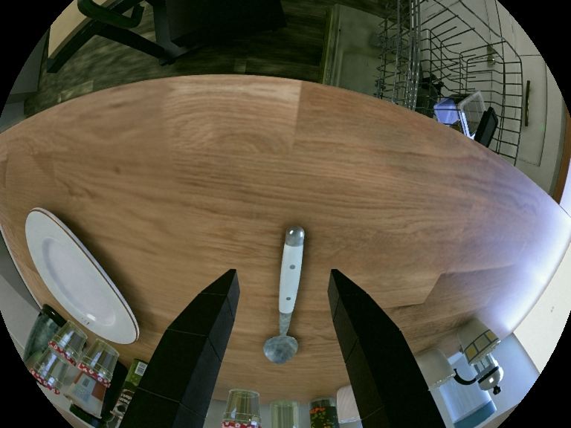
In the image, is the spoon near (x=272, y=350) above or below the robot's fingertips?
Below
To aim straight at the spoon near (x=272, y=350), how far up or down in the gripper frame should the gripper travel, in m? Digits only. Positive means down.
+0.168
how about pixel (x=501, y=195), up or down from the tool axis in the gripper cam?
up
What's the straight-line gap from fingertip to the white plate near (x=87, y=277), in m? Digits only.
0.277
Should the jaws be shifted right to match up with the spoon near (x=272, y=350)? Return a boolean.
False
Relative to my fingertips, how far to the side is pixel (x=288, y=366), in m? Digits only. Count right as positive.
+0.006
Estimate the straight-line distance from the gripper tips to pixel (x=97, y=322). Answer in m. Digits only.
0.355
